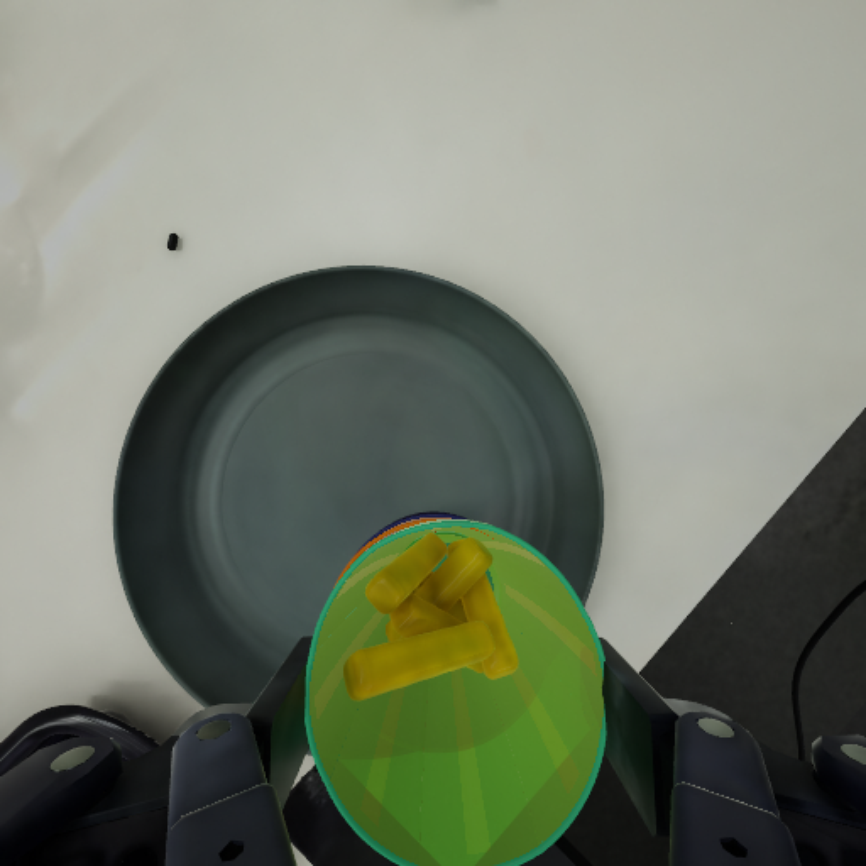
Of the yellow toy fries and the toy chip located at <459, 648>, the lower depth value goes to the toy chip.
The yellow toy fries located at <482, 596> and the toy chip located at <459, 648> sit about 3 centimeters from each other.
